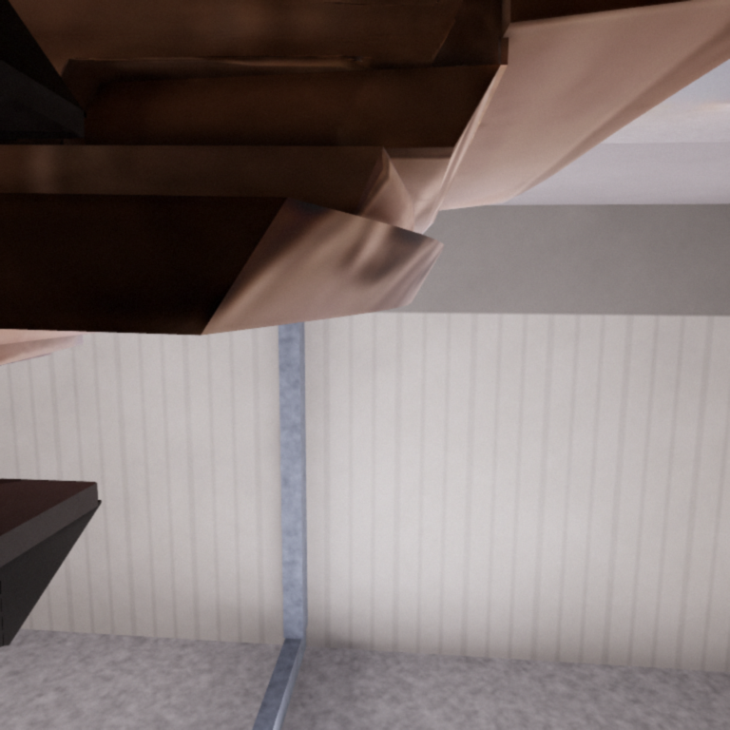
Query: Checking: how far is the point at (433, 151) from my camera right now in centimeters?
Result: 16.9 cm
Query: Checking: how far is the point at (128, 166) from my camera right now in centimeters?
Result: 16.6 cm
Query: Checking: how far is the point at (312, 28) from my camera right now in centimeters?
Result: 15.8 cm
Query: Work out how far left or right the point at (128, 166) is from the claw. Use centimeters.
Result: 1.1 cm to the right
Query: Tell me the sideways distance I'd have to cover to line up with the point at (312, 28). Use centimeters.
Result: 6.4 cm to the right
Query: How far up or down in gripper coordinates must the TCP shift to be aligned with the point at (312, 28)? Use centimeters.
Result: 7.7 cm up
